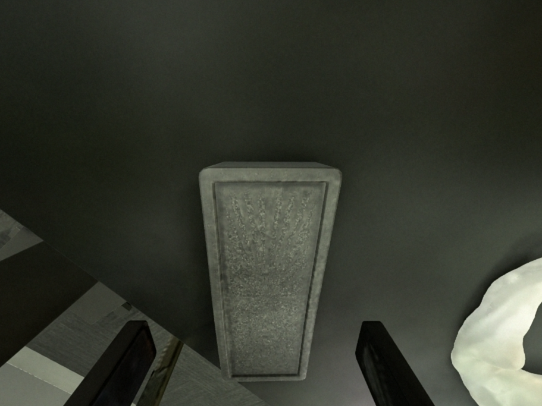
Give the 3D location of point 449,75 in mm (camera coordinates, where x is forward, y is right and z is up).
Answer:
(84, 73, 52)

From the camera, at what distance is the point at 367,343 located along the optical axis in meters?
0.069

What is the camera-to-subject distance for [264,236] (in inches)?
2.89

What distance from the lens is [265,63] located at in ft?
0.262

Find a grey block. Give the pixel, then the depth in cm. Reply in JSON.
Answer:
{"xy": [263, 318], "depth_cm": 8.8}

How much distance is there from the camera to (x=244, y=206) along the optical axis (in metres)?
0.069

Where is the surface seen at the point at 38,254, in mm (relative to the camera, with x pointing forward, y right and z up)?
(206, -274, -62)

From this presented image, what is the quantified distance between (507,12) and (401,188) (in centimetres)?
7.0

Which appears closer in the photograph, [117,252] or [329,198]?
[329,198]

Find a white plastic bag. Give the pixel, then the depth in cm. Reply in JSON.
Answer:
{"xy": [492, 382], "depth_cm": 14.0}

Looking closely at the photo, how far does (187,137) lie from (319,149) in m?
0.062

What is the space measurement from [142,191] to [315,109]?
0.093 meters

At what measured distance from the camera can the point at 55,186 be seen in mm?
93

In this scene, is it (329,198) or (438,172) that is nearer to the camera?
(329,198)

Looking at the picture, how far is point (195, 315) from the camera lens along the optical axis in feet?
0.409

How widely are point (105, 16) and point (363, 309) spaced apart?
19.8cm

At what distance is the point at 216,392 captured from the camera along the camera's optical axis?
1.387m

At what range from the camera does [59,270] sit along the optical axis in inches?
8.39

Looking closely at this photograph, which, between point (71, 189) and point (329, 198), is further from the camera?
point (71, 189)
